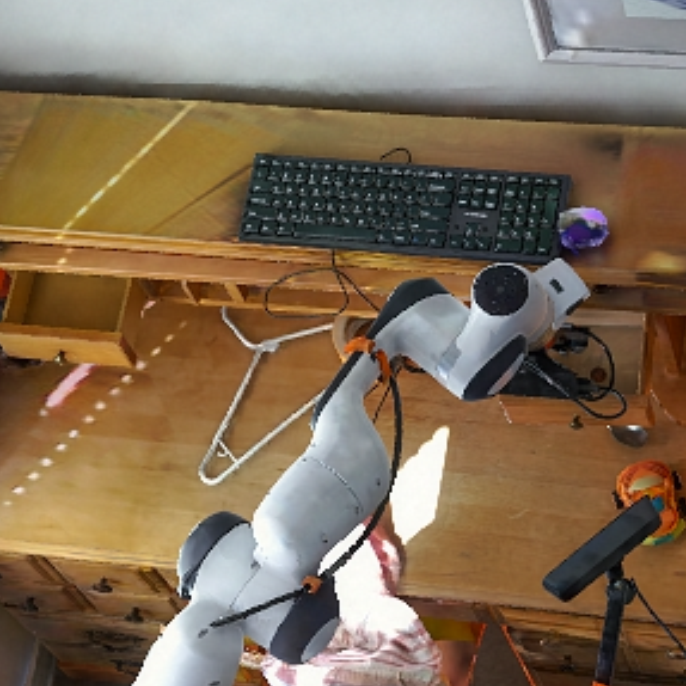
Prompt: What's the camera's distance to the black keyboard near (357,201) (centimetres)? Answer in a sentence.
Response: The camera depth at the black keyboard near (357,201) is 348 cm.

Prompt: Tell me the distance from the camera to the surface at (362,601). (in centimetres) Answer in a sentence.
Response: Along the camera's viewing axis, the surface at (362,601) is 371 cm out.

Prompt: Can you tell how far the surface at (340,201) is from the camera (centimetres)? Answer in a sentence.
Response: Seen from the camera, the surface at (340,201) lies at a depth of 349 cm.

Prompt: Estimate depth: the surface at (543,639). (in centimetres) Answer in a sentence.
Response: The surface at (543,639) sits 372 cm from the camera.

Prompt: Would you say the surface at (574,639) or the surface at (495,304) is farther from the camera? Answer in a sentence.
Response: In this photo, of the surface at (574,639) and the surface at (495,304), the more distant one is the surface at (574,639).

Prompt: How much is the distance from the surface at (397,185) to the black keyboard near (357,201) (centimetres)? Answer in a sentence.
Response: The straight-line distance between the surface at (397,185) and the black keyboard near (357,201) is 6 cm.

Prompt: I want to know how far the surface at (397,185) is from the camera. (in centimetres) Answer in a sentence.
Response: The surface at (397,185) has a depth from the camera of 347 cm.

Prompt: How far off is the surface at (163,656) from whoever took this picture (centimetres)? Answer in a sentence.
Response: The surface at (163,656) lies at roughly 308 cm from the camera.

